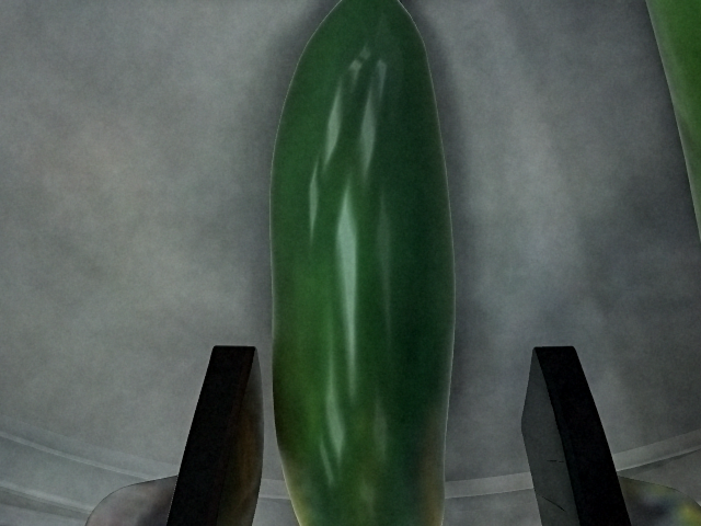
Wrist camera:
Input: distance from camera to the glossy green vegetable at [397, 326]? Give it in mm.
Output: Around 104 mm.
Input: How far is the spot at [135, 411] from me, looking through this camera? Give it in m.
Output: The depth is 0.154 m.
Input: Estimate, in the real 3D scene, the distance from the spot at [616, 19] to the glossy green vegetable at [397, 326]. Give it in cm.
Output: Somewhere around 5.5 cm.
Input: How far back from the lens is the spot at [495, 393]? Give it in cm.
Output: The spot at [495, 393] sits about 14.9 cm away.
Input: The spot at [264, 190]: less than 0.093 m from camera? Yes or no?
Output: no
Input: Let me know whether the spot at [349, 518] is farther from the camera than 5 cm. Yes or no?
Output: yes
